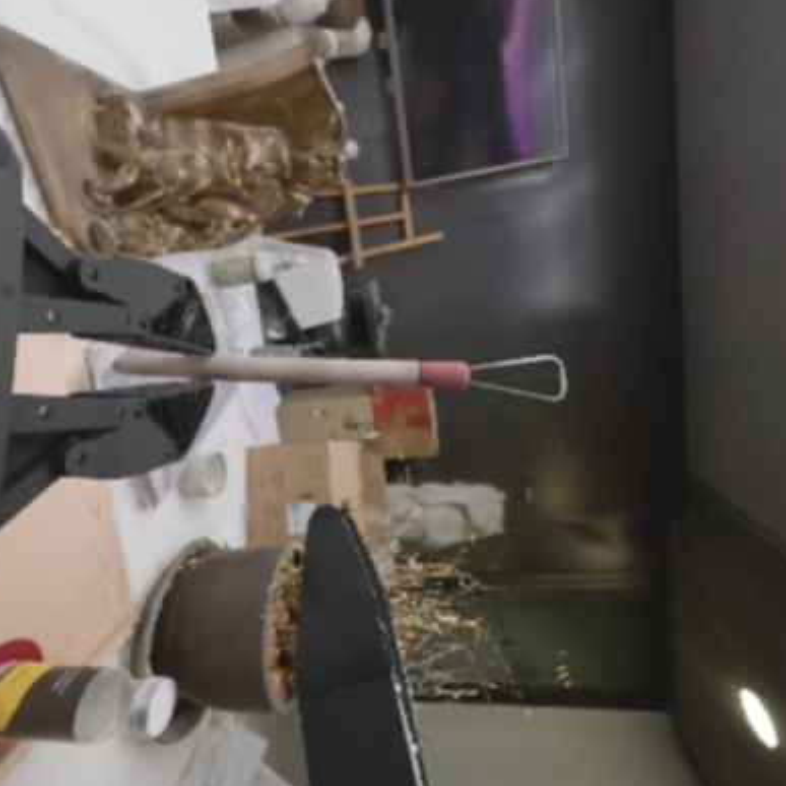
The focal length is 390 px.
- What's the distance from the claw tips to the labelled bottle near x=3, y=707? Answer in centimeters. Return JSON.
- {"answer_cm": 44.7}
